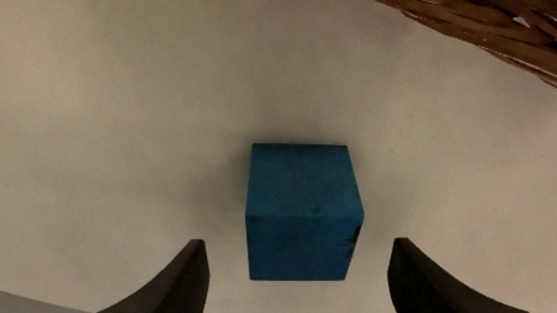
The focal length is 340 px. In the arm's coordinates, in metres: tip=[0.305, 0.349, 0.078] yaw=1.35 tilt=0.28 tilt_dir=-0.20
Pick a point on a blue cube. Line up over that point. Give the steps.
Blue cube: pixel (308, 196)
Spot straight below the gripper: (299, 245)
Error right in the image: about 0.004 m
Error up in the image: about 0.019 m
Image right, in the arm's axes = (cos(yaw), sin(yaw)) = (cos(1.35), sin(1.35)) = (0.219, 0.976)
Image up, in the arm's axes = (-sin(yaw), cos(yaw)) = (-0.976, 0.219)
Move = error right * image right + error up * image up = 0.004 * (0.219, 0.976) + 0.019 * (-0.976, 0.219) = (-0.018, 0.008) m
Goal = tip + move = (0.305, 0.349) + (-0.018, 0.008) = (0.287, 0.357) m
Distance to move = sqrt((-0.018)^2 + 0.008^2) = 0.01970 m
Lined up before the move (within 0.02 m)? 0.01970 < 0.02, so yes
